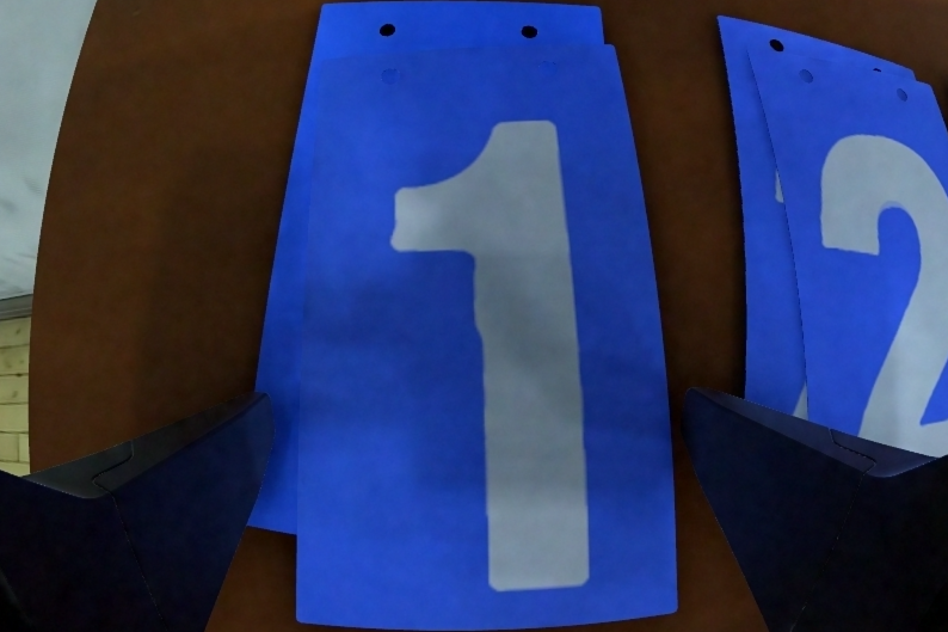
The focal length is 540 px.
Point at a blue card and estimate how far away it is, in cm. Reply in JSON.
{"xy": [493, 480], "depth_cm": 10.5}
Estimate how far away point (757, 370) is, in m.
0.11
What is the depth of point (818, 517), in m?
0.06
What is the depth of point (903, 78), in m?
0.13
